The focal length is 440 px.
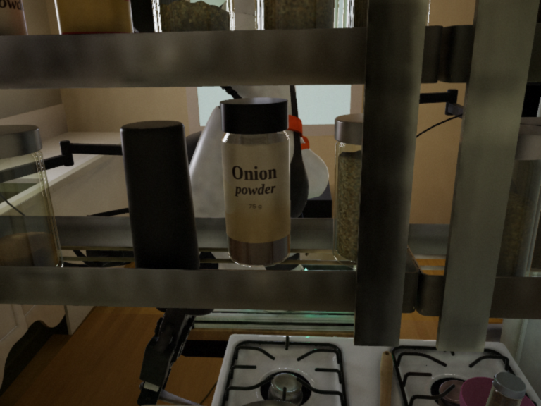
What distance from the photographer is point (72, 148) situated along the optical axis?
1213 millimetres

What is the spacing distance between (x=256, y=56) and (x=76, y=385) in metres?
2.392

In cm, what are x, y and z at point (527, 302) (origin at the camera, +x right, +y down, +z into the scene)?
(13.8, 5.3, 23.5)

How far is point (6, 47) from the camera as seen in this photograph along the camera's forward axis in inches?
8.34

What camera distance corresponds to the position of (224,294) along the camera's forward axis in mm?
248

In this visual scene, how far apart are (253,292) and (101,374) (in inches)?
91.51

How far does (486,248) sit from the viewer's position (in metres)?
0.222

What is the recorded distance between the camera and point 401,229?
0.222 m

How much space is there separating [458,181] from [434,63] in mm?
57

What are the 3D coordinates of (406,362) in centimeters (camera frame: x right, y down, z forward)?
(29.2, 34.2, 93.4)

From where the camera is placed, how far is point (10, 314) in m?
1.965

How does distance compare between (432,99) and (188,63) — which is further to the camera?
(432,99)

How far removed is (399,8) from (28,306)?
235.8 cm

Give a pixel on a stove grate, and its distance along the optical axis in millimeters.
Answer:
[225,397], 818 millimeters

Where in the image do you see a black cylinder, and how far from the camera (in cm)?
[159, 249], 25.4 cm

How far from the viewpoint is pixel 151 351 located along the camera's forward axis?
0.450 m

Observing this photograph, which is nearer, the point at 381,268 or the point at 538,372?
the point at 381,268

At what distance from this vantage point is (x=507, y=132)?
0.203 metres

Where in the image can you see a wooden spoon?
(386, 376)

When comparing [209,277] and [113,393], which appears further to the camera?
[113,393]

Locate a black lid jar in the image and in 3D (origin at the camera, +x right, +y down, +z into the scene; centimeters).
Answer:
(258, 174), at (-0.7, -1.7, 25.8)
